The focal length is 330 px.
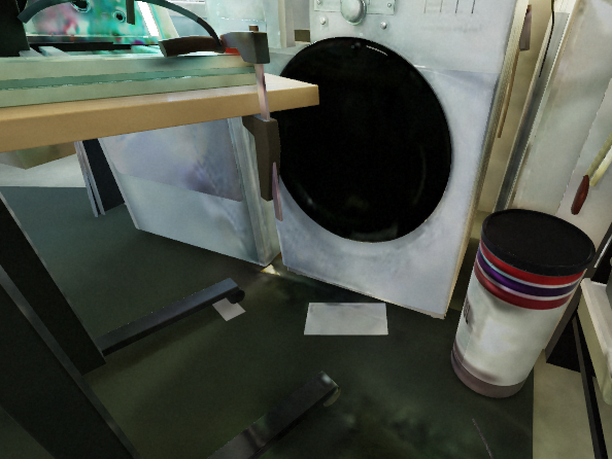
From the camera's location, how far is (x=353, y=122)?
2.809 feet

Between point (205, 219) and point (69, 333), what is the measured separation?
0.647 metres

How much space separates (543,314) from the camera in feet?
2.220

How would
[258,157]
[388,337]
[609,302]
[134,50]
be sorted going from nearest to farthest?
[258,157], [134,50], [609,302], [388,337]

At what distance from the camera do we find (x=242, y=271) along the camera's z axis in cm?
153.3

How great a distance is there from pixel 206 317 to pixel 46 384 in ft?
2.645

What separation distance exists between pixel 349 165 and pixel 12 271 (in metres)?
0.791

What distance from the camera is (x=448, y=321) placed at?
3.759ft

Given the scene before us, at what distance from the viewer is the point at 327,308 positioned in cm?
128.1

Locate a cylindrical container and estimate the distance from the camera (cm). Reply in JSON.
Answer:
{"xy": [502, 314], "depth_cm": 72.5}

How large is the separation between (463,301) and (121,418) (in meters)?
1.172

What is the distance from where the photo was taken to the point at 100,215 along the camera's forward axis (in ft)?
6.758

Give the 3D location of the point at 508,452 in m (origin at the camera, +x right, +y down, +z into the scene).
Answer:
(0.547, 0.596, 0.757)

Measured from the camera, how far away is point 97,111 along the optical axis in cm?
40.2

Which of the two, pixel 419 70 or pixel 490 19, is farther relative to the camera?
pixel 419 70

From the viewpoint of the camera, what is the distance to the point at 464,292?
1.263 metres

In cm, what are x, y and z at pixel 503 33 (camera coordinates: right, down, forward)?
(41.9, -40.3, 63.5)

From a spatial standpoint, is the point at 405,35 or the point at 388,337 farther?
the point at 388,337
